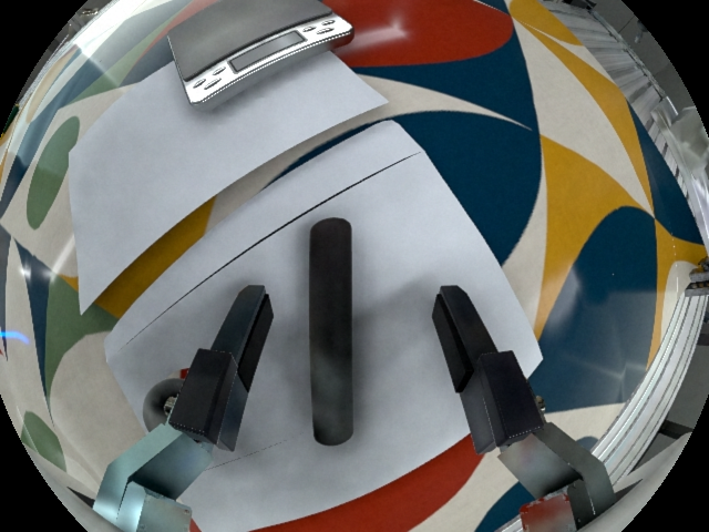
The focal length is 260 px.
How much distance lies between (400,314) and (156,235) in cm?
11.8

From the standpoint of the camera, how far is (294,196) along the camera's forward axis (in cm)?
10.7

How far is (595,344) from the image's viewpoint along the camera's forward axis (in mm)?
104

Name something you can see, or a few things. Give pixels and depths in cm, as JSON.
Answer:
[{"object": "dark bar", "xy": [326, 316], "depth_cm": 8.5}, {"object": "silver pocket scale", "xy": [236, 59], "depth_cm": 10.3}]

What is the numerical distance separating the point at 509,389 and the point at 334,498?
0.096 metres

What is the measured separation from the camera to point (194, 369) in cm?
5.3

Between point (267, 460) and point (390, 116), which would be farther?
point (390, 116)

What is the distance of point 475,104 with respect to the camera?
118mm

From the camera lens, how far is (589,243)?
0.366ft

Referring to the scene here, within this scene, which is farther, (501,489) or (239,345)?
(501,489)

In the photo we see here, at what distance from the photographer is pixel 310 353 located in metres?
0.087

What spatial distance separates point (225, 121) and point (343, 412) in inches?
5.79

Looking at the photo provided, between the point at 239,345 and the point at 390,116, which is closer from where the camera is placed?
the point at 239,345

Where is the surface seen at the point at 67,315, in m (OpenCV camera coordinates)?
(-0.205, 0.035, 0.100)

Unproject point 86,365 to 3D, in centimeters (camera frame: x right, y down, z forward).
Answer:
(-17.8, 6.6, 9.7)

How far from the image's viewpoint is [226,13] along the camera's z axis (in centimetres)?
10.6

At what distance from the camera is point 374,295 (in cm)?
10.4

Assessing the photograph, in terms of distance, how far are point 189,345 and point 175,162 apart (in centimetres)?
9.5
